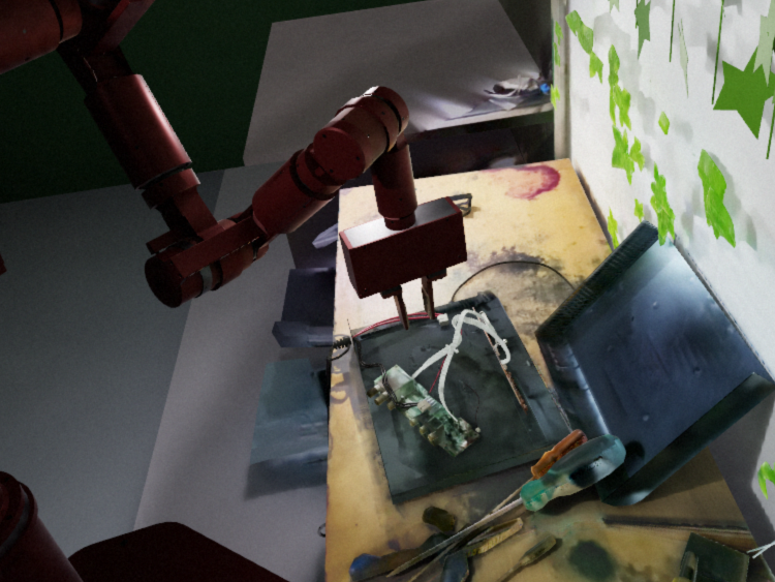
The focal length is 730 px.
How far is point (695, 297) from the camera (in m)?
0.830
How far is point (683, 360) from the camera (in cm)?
80.2
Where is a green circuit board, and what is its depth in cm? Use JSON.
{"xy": [439, 427], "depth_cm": 83.2}
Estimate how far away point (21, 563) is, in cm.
85.5
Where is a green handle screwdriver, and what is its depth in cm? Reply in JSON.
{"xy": [610, 449], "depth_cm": 76.4}
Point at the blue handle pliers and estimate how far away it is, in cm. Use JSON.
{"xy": [469, 546], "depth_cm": 74.0}
